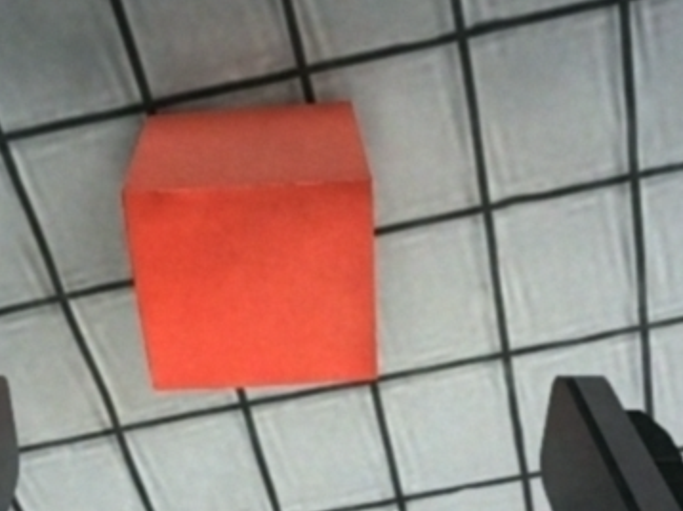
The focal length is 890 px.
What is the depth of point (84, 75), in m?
0.212
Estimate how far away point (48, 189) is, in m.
0.226
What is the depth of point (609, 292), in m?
0.241
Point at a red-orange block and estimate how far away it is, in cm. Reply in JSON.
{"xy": [260, 231], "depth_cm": 17.9}
